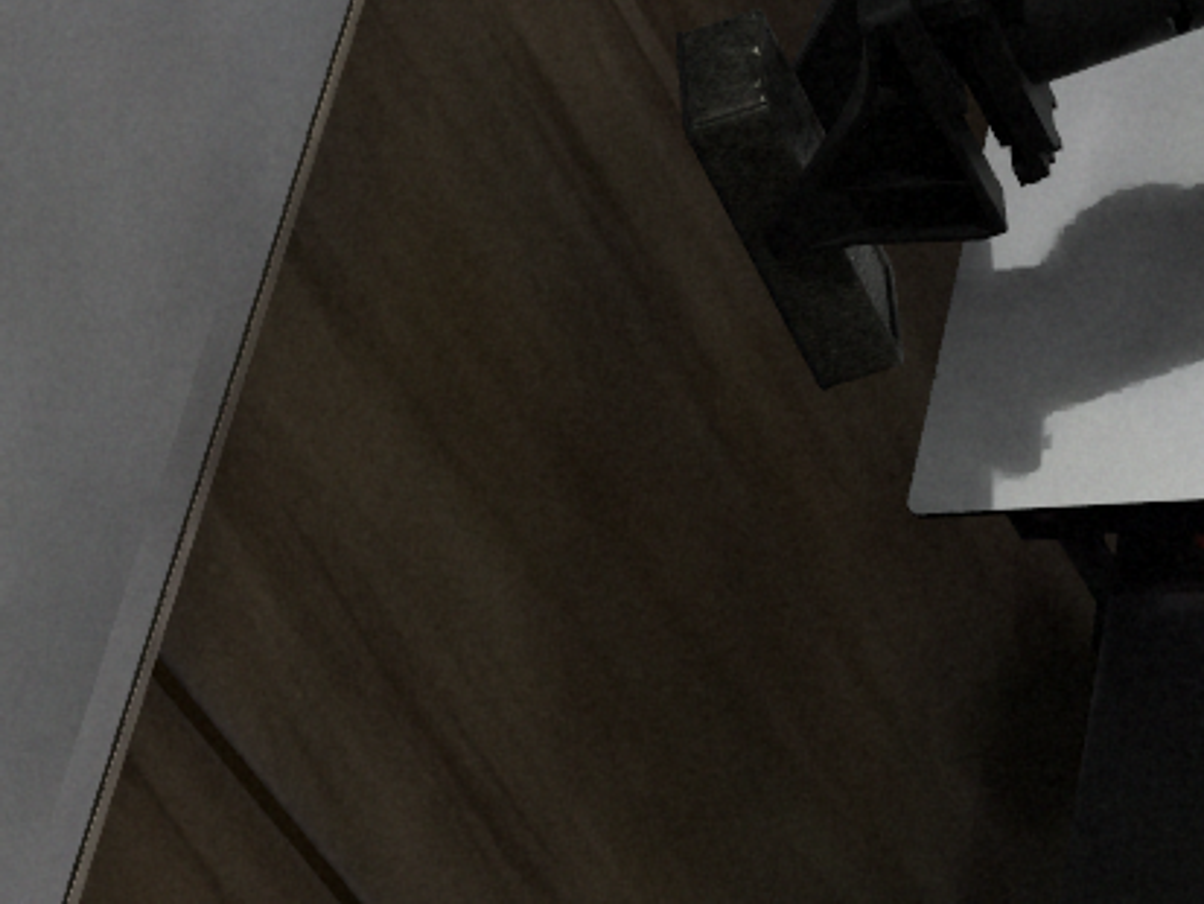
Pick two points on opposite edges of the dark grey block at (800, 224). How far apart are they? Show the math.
Real size ≈ 13.2 cm
Opposite edges: (701, 26), (874, 372)
Size in pixels = √((874 - 701)² + (372 - 26)²) = 387 px
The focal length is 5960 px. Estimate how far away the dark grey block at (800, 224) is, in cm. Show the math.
Distance from the camera = focal length × real size / size in pixels = 5960 × 13.2 / 387 = 203.3 cm
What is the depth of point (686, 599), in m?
2.578
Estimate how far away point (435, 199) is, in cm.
236.9
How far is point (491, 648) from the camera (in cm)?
240.4
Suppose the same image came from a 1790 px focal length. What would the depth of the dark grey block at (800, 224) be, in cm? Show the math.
Distance from the camera = focal length × real size / size in pixels = 1790 × 13.2 / 387 = 61.1 cm
